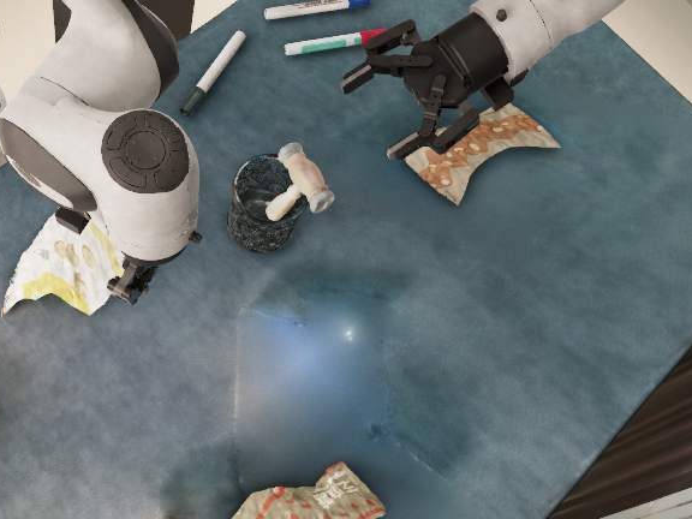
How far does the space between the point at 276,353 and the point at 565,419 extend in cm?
35.5

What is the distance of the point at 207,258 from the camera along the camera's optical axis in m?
1.29

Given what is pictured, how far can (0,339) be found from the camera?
1210mm

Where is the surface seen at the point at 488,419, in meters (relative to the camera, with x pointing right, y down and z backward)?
(0.168, 0.189, -1.293)

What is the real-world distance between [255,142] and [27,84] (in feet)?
1.53

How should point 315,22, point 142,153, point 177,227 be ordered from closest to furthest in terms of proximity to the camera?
point 142,153 → point 177,227 → point 315,22

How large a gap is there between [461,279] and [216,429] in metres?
0.36

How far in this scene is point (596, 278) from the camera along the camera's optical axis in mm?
1391

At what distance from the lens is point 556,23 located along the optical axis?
1.15 m

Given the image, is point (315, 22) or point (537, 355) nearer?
point (537, 355)

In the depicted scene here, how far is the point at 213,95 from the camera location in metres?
1.37

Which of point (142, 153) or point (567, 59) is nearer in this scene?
point (142, 153)

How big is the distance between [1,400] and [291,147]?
420mm

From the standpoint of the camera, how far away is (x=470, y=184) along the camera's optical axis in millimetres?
1402

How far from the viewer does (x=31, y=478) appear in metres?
1.16

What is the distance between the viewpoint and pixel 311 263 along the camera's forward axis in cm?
131.8

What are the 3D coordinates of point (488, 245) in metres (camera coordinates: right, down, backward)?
(0.179, -0.017, -1.376)
